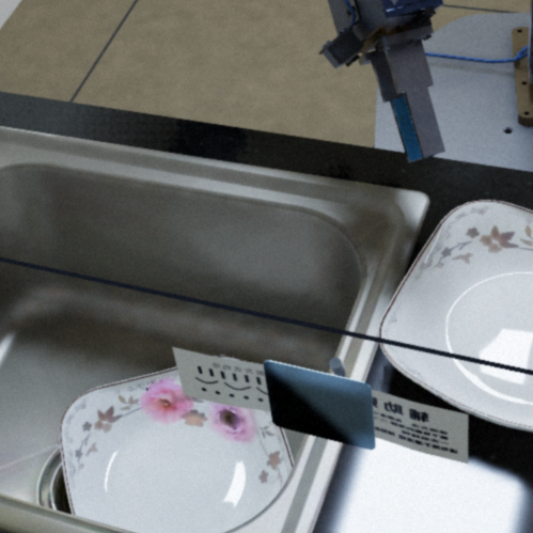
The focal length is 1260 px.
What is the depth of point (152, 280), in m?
1.161
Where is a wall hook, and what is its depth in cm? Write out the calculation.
Pixel: (304, 393)
Edges: (175, 359), (467, 432)
Apparent size = √((467 − 175)² + (432 − 359)²) = 301 px
Physical size ≈ 11.1 cm
Depth = focal length × physical size ÷ apparent size = 1260 × 11.1 ÷ 301 = 46.5 cm
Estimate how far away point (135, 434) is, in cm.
108.3
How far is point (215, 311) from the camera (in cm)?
115.2
